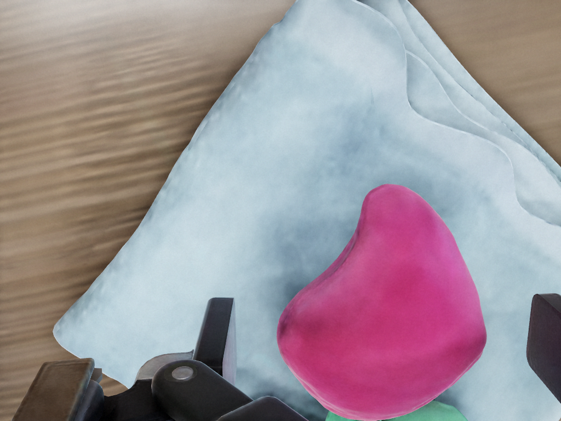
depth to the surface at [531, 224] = 19.4 cm
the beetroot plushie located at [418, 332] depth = 15.2 cm
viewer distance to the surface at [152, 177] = 20.9 cm
